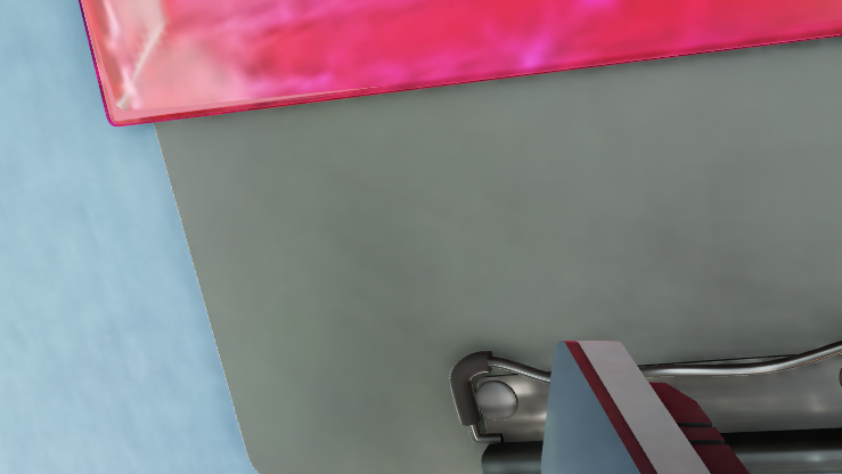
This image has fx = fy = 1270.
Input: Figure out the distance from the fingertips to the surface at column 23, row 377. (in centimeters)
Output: 21.7 centimeters, roughly.
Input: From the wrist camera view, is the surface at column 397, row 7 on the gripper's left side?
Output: No.
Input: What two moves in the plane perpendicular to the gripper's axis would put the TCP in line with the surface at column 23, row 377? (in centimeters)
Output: Go 6.7 centimeters left and 8.3 centimeters down.
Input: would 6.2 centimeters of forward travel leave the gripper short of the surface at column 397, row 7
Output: Yes.
